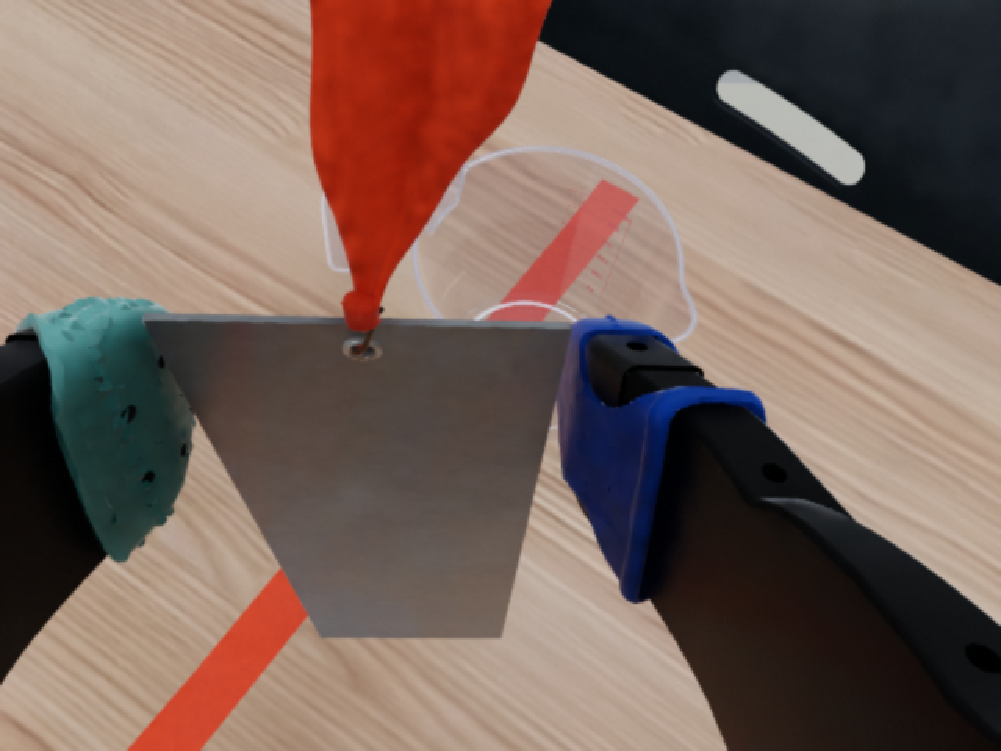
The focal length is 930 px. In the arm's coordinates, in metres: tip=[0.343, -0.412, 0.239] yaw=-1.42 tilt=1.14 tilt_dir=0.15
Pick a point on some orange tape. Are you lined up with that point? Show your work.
Orange tape: pixel (265, 636)
Where the gripper would land if lowered vertically: (417, 671)
Gap right in the picture: about -0.055 m
Gap up in the picture: about 0.011 m
Picture right, in the arm's axes = (cos(yaw), sin(yaw)) = (cos(-1.42), sin(-1.42)) = (0.150, -0.989)
Picture up, in the arm's axes = (-sin(yaw), cos(yaw)) = (0.989, 0.150)
Move = gap right * picture right + gap up * picture up = -0.055 * (0.150, -0.989) + 0.011 * (0.989, 0.150) = (0.003, 0.056) m
New position = tip + move = (0.343, -0.412) + (0.003, 0.056) = (0.346, -0.356) m
Distance to move = sqrt(0.003^2 + 0.056^2) = 0.056 m
Lined up (within 0.02 m)? 0.056 >= 0.02, so no
